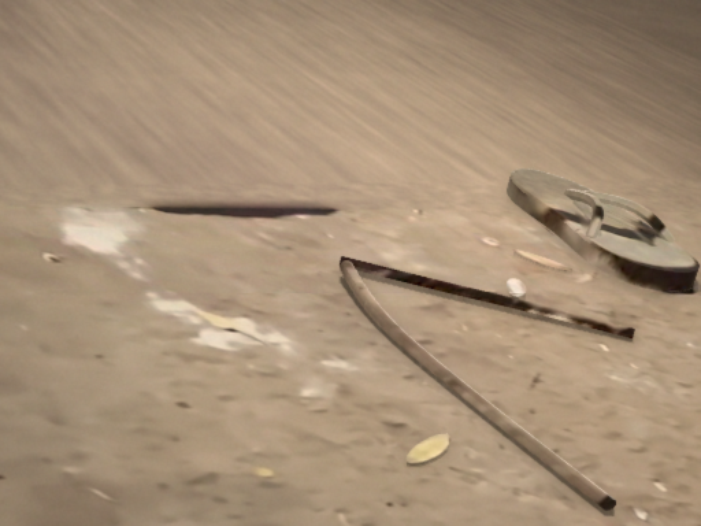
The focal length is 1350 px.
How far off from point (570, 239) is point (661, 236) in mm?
103

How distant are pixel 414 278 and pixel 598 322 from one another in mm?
177

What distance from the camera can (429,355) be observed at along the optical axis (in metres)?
1.131

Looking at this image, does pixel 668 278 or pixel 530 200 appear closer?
pixel 668 278

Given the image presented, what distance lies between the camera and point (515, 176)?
1568 millimetres

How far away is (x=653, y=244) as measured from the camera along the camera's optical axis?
4.764 feet

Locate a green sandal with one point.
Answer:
(615, 230)

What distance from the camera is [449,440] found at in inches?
40.43

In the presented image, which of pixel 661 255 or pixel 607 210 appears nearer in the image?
pixel 661 255

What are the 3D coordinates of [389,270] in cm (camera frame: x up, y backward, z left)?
(-0.7, -127.3, -3.7)

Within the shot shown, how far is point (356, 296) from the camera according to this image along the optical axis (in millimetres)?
1221

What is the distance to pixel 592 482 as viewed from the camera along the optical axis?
999 millimetres

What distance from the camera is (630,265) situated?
1.393 m

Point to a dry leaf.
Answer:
(433, 449)

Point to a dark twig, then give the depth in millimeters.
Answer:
(368, 270), 1275 millimeters

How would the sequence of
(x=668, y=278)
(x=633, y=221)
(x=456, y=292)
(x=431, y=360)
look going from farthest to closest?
(x=633, y=221), (x=668, y=278), (x=456, y=292), (x=431, y=360)

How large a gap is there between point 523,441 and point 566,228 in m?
0.470

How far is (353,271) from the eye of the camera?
124.3 centimetres

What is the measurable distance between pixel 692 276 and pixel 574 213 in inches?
6.06

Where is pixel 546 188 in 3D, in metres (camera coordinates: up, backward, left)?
(0.086, -1.551, -0.225)

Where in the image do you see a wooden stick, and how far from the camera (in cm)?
(508, 426), 105.4 cm
